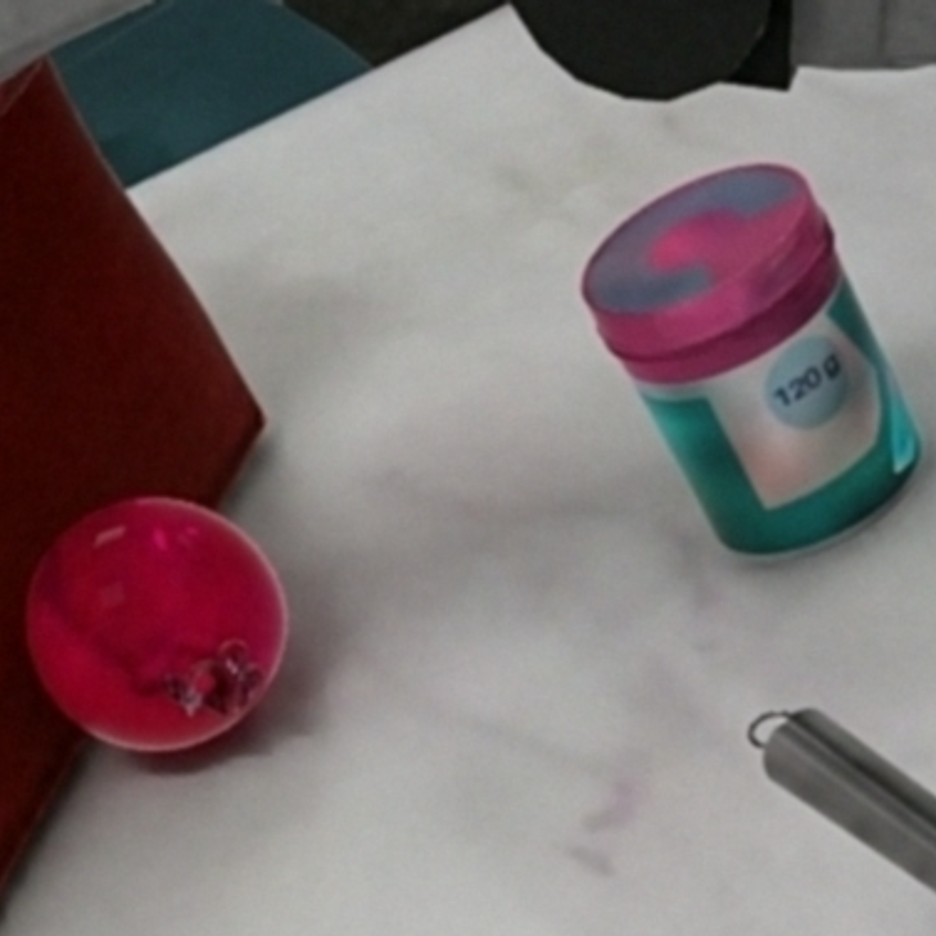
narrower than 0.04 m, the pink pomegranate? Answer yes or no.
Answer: No
